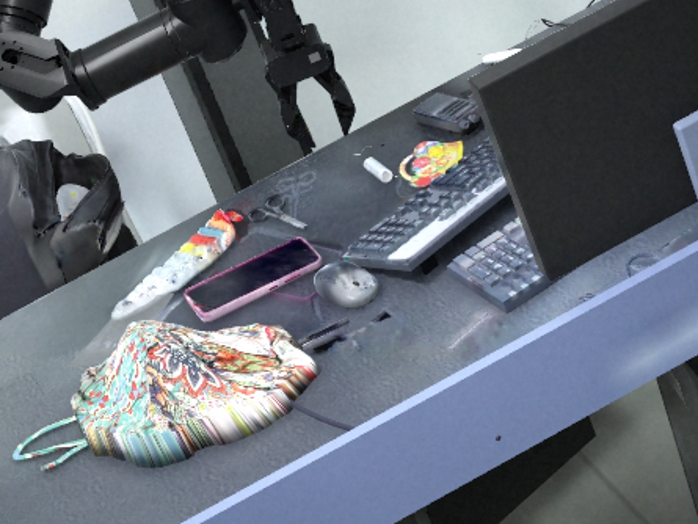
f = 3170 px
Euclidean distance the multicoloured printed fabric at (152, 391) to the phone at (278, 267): 0.3m
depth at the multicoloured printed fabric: 4.0m
